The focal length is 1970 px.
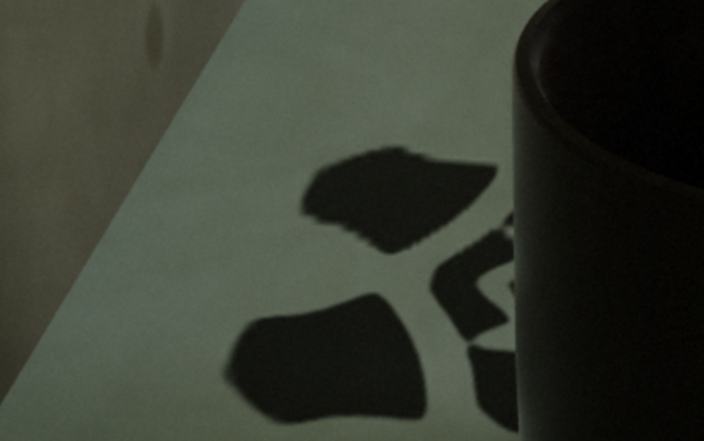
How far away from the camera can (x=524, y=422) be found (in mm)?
238

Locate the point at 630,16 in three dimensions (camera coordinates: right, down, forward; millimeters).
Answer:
(35, -26, 246)

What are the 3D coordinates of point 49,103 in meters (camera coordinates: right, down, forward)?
(-0.048, -0.019, 0.317)

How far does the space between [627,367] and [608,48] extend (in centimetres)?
5.2

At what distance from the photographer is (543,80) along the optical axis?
9.05 inches

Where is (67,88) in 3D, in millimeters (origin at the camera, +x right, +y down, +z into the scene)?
(-46, -22, 325)

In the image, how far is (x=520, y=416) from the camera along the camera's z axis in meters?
0.240

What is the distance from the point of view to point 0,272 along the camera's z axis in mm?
302

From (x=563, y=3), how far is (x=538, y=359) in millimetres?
43

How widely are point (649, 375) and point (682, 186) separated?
0.023m

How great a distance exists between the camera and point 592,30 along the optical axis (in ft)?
0.792

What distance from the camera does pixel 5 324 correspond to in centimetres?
30.5

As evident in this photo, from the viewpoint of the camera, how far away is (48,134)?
318 mm

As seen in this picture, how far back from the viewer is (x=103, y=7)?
0.340m

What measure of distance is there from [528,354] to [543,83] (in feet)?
0.104

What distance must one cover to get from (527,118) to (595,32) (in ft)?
0.109

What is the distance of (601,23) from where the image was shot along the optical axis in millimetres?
242
